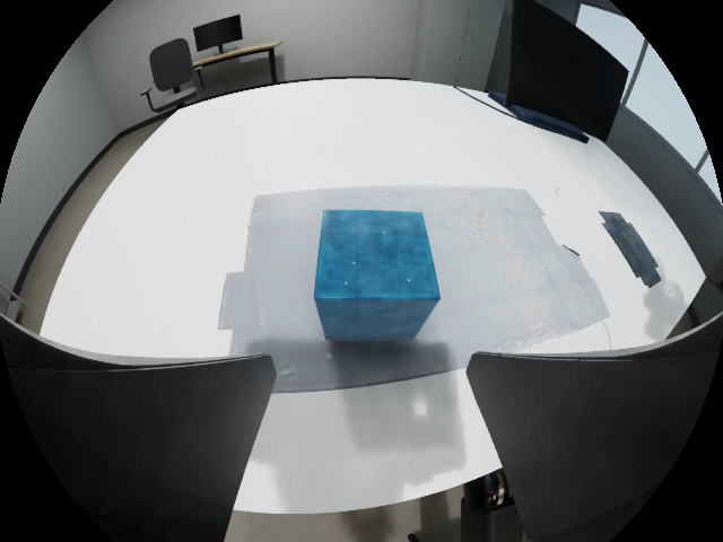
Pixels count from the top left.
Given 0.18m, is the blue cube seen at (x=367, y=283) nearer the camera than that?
Yes.
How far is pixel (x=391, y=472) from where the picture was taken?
0.113m.
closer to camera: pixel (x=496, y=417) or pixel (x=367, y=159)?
Pixel (x=496, y=417).
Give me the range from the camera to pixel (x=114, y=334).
0.142m.
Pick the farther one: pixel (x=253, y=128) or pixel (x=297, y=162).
Pixel (x=253, y=128).
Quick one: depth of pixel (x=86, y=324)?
0.141m.
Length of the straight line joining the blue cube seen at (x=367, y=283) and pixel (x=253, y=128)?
0.370m.
